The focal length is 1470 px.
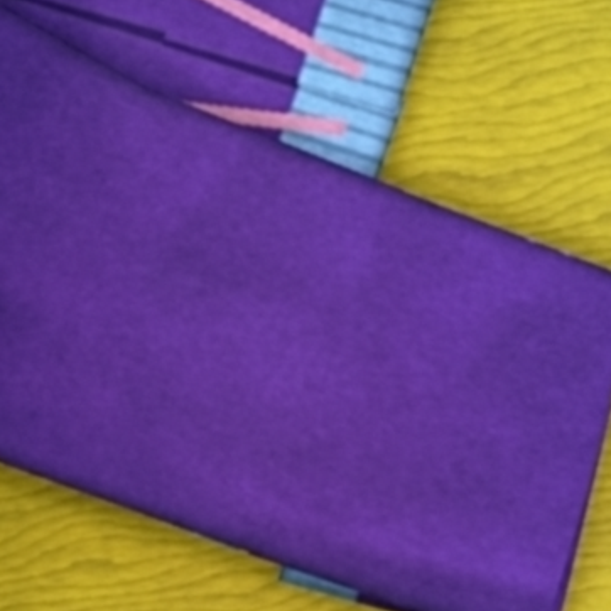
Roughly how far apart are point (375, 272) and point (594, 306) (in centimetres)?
6.6

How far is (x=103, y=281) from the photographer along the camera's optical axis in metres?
0.446

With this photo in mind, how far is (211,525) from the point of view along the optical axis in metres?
0.431

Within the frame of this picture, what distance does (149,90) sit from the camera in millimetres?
457

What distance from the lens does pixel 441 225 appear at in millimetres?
444

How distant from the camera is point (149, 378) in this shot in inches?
17.31

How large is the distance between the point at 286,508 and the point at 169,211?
9.7 centimetres

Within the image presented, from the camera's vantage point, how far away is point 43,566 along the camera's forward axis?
44.0 cm

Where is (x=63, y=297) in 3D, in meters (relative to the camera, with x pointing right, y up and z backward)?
(-0.074, 0.002, -0.446)

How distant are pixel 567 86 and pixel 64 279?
0.166 metres

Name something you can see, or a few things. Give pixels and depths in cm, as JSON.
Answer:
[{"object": "purple trousers", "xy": [203, 167], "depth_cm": 45.1}]

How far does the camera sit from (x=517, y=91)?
45.9 centimetres

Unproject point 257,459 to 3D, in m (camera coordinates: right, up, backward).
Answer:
(-0.014, -0.046, -0.434)

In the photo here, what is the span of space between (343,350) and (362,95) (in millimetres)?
81

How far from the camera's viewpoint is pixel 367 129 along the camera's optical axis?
455 millimetres
